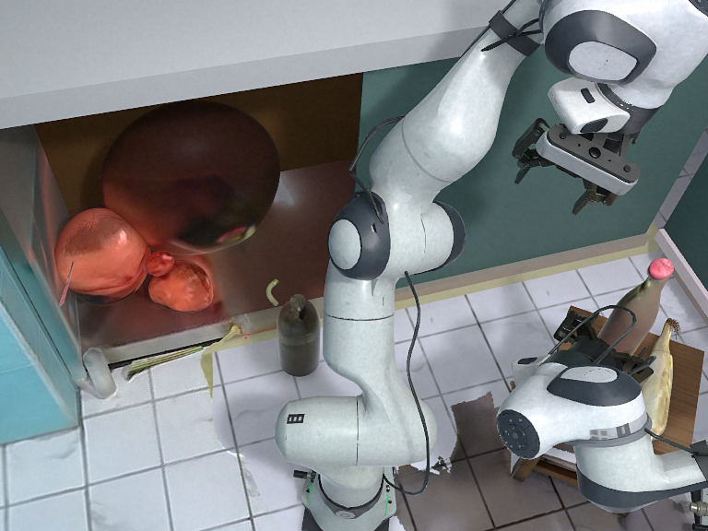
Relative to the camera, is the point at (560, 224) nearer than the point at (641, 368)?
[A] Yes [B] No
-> B
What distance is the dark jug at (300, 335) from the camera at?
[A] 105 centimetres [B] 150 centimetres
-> B
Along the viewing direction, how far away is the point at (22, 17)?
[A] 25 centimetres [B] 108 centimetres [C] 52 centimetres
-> B
